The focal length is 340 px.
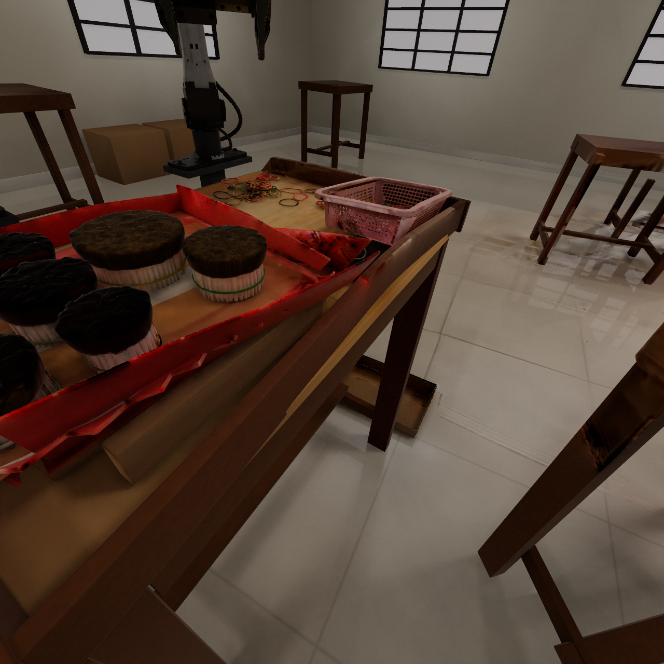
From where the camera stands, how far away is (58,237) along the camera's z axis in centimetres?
34.7

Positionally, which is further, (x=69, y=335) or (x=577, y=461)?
(x=577, y=461)

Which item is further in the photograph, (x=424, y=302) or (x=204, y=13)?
(x=424, y=302)

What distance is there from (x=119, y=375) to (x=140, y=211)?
0.229 m

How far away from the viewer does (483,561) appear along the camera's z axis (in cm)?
82.6

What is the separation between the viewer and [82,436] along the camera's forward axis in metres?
0.200

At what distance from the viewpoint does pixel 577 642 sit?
601mm

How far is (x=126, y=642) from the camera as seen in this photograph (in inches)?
8.71

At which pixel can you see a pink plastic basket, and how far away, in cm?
[406,226], 46.4 cm

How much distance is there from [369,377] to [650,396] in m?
0.939

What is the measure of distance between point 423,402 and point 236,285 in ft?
3.501

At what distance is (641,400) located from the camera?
17.03 inches

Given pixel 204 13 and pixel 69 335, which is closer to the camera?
pixel 69 335

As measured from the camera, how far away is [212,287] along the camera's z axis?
0.997 feet

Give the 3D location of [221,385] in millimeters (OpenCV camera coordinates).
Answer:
(-87, 42, 263)

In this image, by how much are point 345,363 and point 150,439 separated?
0.231 metres

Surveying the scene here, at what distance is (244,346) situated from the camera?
0.278 m

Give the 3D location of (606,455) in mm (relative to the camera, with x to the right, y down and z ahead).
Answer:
(398, 179, 487)
